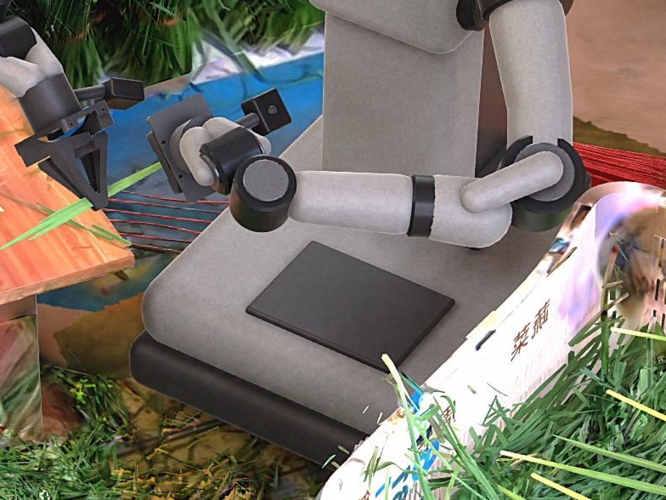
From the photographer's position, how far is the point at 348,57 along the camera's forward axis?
3.71m

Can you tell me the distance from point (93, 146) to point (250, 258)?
47.0 cm

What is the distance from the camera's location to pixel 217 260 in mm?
3928

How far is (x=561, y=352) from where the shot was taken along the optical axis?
3795mm

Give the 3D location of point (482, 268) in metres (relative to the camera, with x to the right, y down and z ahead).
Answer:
(0.177, 0.022, 3.929)

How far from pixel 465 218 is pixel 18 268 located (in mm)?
638

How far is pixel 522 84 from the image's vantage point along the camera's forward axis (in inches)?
133.76

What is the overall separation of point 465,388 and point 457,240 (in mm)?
265

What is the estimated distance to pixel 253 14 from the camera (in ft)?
15.06

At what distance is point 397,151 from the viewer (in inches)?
147.90

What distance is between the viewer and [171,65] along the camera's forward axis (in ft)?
14.78

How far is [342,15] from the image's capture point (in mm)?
3645

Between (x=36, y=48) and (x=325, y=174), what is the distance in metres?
0.38

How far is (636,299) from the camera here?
12.647 ft

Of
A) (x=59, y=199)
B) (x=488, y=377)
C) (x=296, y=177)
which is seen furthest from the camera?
(x=59, y=199)

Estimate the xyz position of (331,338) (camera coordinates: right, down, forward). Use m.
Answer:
(-0.001, 0.102, 3.817)

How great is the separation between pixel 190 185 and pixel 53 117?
161 mm

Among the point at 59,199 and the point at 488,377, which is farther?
the point at 59,199

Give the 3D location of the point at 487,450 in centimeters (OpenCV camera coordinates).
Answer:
(16.9, 21.9, 362.2)

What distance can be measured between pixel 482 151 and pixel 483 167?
0.095ft

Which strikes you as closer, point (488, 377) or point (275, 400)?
point (488, 377)

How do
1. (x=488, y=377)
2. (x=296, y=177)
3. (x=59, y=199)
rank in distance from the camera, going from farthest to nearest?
(x=59, y=199), (x=488, y=377), (x=296, y=177)
